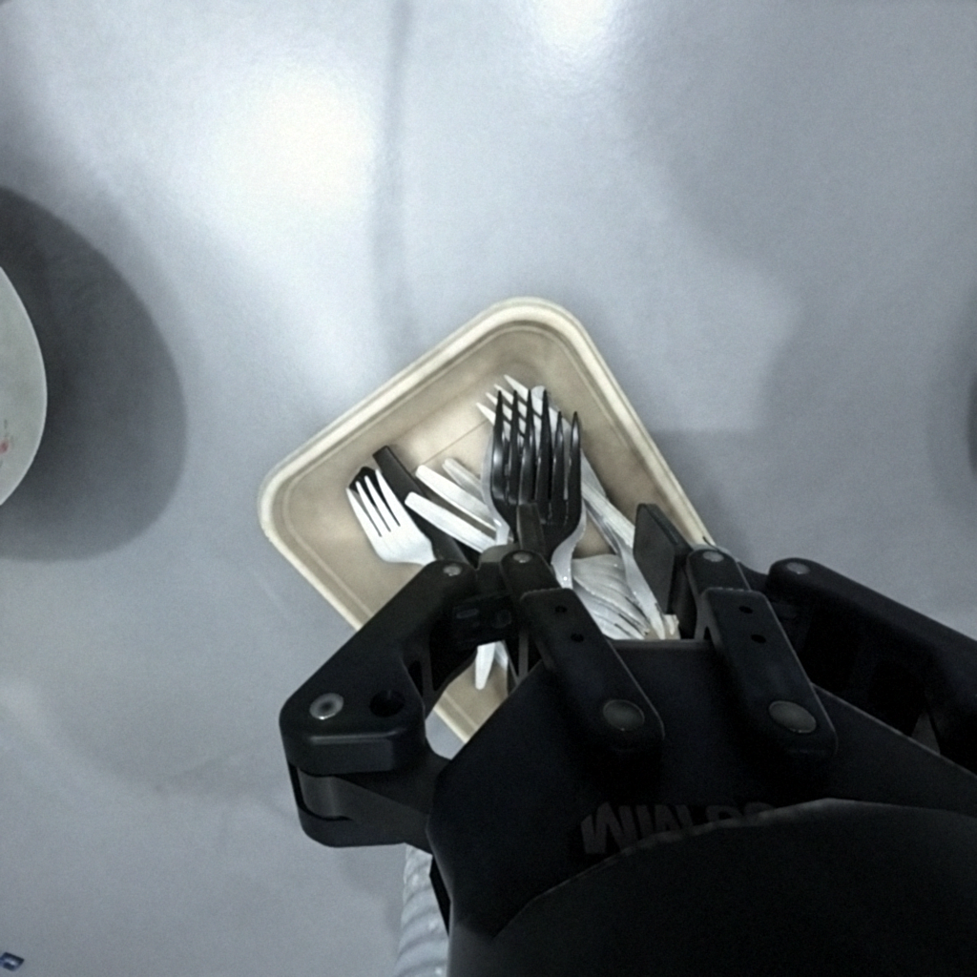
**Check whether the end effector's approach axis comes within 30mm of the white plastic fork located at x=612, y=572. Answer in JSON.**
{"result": false}

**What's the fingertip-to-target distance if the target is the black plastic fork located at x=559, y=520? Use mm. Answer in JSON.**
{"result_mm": 38}

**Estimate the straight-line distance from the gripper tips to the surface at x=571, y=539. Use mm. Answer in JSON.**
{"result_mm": 68}

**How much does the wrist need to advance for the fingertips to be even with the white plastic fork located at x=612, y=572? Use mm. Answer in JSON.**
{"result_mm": 53}

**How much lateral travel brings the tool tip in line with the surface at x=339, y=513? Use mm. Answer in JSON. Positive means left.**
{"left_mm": 106}

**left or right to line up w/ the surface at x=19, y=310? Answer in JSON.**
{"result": "left"}

